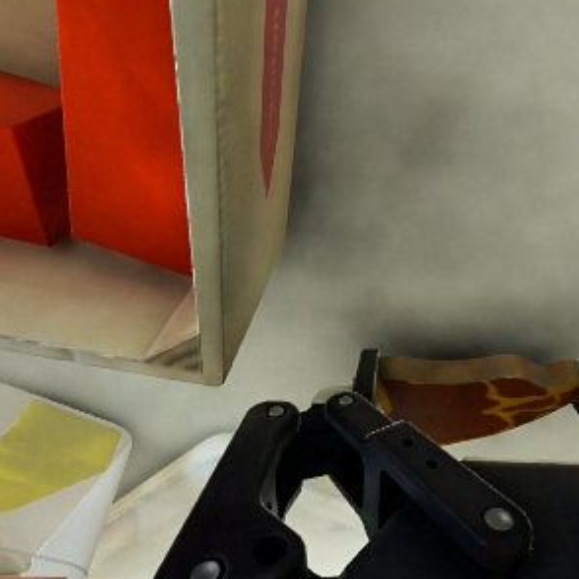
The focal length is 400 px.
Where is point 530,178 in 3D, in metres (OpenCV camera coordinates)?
(0.075, -0.033, 0.109)

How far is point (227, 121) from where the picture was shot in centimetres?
6.6

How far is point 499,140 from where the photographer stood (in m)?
0.107

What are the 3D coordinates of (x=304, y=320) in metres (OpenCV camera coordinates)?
(0.011, 0.014, 0.165)

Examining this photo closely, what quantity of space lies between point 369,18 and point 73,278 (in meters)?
0.095

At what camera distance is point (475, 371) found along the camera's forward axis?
13.3cm

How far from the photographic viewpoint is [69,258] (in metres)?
0.123

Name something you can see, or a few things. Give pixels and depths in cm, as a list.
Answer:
- brown toy food slice (450, 400): 14.2 cm

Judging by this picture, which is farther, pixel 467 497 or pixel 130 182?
pixel 130 182

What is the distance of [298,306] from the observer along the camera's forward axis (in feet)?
0.530

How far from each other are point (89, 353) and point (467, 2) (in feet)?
0.380

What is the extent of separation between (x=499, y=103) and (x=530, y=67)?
0.035ft

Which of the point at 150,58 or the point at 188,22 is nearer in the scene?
the point at 188,22

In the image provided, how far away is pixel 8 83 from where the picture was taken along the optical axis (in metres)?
0.125

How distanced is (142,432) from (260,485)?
0.555 feet

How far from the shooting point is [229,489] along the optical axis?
0.086m

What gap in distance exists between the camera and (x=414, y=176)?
12.0 centimetres
